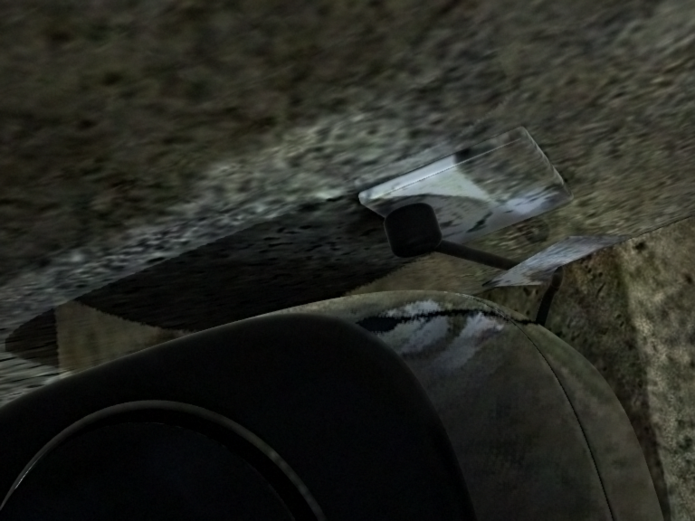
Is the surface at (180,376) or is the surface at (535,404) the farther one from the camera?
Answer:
the surface at (535,404)
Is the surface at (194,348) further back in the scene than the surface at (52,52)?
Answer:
yes
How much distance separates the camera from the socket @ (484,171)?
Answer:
roughly 39.9cm
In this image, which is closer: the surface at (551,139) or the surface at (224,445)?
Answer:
the surface at (224,445)
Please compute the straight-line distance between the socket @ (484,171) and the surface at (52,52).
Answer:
roughly 20.2cm
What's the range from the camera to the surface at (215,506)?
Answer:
roughly 31.7cm
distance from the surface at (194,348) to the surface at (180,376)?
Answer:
roughly 1.1cm
